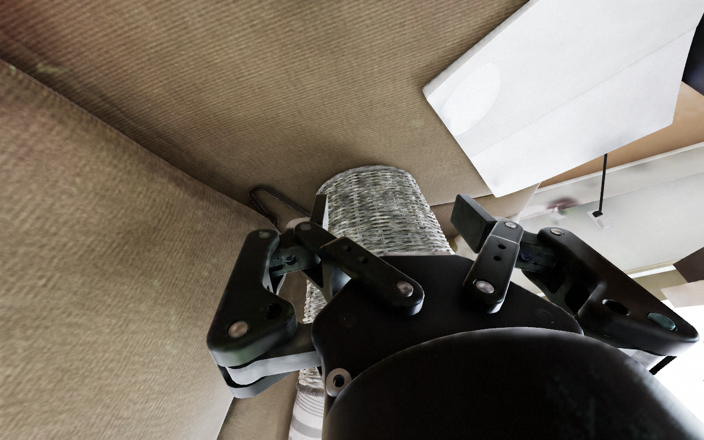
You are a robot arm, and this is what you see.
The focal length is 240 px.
Horizontally, the dark bent rod is offset from the gripper to the left.
The fingertips would draw even with the dark bent rod after a forward move of 21.7 cm.
To land the fingertips on point [5, 134], translate the gripper 24.6 cm left, 4.4 cm up and 1.0 cm forward.
The remaining forward travel before the fingers are even with the grey wicker basket at [359, 174] is 18.3 cm.
For the fingers to line up with the grey wicker basket at [359, 174], the hand should shift 0.9 cm left.
